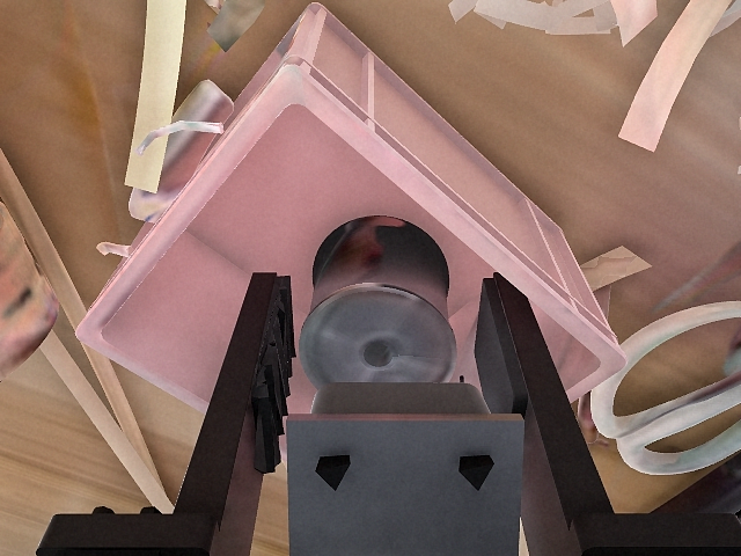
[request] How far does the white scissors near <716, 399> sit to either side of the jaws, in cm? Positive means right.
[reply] 12.8
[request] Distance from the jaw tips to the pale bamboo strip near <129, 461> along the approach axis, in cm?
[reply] 3.5
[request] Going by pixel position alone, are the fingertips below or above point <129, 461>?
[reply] above
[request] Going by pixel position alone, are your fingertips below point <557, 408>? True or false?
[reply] false
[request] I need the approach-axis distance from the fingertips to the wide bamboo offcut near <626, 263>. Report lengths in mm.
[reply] 36
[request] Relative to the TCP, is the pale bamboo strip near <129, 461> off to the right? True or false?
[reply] false
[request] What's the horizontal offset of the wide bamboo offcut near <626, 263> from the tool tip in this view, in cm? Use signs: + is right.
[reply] 8.2
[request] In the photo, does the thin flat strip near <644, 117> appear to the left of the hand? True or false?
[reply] false
